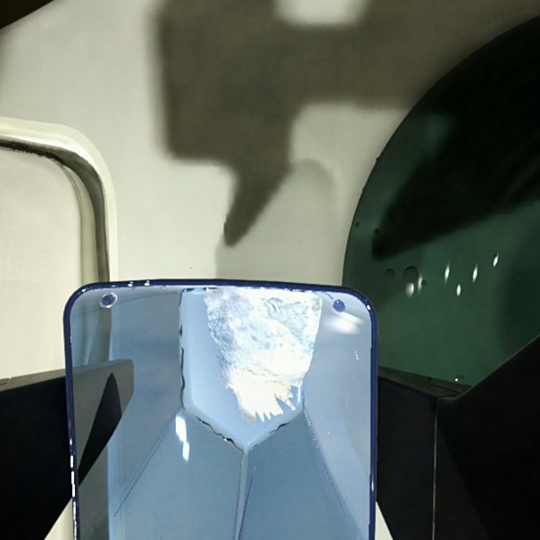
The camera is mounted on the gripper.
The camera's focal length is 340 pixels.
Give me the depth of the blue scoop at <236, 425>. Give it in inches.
Approximately 5.6 in.
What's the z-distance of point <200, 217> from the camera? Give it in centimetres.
Approximately 15.4 cm.
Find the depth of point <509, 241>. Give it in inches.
Approximately 5.5 in.
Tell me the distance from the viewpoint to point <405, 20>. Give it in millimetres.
Approximately 144 mm.
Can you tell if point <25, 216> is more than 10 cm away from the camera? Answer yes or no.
Yes.
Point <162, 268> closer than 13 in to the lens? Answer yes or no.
Yes.
